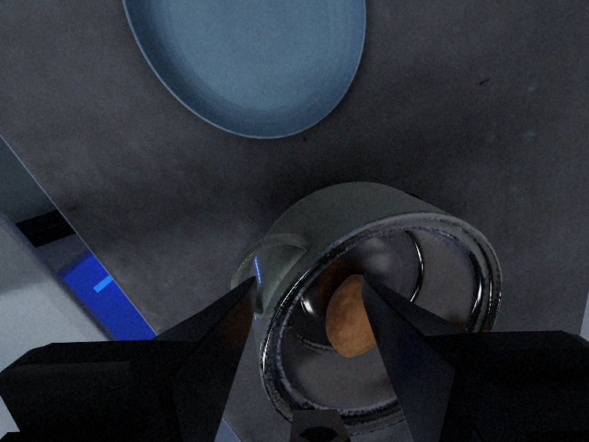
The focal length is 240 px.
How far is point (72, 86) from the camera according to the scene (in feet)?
0.734

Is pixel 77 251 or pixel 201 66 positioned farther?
pixel 77 251

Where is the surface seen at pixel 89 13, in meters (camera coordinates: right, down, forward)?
(-0.161, -0.167, 0.210)

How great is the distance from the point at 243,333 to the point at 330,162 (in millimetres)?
224

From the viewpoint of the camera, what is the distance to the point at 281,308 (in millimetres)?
174

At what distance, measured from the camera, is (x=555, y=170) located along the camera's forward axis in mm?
356

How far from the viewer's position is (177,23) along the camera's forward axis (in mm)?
217

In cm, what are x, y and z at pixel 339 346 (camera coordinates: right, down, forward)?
(5.1, 13.2, 25.4)

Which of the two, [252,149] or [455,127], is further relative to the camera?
[455,127]

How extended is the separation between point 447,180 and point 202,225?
32.6 cm

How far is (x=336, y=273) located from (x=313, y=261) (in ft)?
0.395

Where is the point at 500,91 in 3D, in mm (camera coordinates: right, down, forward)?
(275, -170, 295)

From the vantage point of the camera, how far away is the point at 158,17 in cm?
21.2

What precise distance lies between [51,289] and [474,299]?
1.424 feet

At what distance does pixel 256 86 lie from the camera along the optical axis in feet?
0.795

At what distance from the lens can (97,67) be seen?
222 millimetres

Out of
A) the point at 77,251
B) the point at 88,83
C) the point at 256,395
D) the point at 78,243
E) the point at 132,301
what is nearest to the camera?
the point at 88,83

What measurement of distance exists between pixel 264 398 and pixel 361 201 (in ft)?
1.182

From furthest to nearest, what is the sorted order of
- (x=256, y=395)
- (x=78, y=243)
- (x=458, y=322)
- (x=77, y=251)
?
(x=78, y=243), (x=77, y=251), (x=256, y=395), (x=458, y=322)

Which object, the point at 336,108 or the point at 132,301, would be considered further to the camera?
the point at 132,301

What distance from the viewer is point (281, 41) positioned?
233 mm

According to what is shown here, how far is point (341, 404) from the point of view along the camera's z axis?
250mm

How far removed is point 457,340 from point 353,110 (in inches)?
10.42
